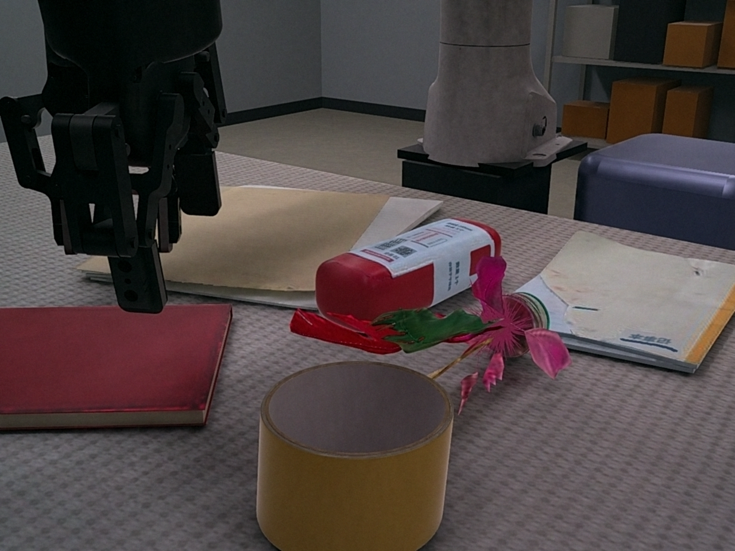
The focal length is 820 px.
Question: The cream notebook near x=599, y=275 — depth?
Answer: 626 millimeters

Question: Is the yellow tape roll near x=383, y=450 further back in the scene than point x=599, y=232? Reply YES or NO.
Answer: NO

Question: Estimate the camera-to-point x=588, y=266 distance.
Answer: 644 millimeters

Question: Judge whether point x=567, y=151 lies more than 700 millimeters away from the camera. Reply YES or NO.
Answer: YES

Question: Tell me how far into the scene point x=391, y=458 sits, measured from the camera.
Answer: 320 millimeters

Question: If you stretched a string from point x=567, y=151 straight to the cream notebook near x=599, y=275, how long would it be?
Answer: 470 millimeters

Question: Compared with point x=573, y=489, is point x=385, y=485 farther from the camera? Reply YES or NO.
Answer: NO

